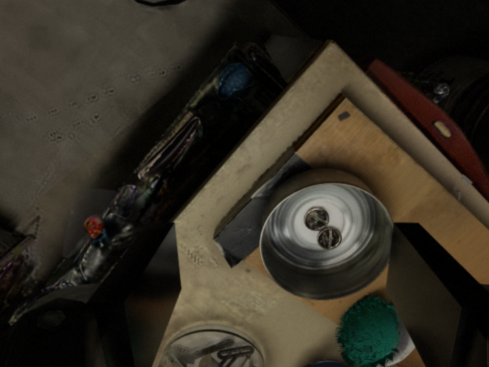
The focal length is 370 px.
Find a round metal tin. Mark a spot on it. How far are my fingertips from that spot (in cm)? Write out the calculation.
Where the fingertips would meet: pixel (282, 248), depth ≈ 10.6 cm
Round metal tin: pixel (369, 238), depth ≈ 27.6 cm
Ahead = object depth - fingertip depth = 27.6 - 10.6 = 17.0 cm
Right of the fingertips ≈ 7.0 cm
Down from the fingertips ≈ 1.3 cm
Total distance = √(ahead² + right² + down²) = √(17.0² + 7.0² + 1.3²) = 18.4 cm
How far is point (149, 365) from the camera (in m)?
0.077
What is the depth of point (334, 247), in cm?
27.4
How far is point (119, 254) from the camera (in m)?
0.465
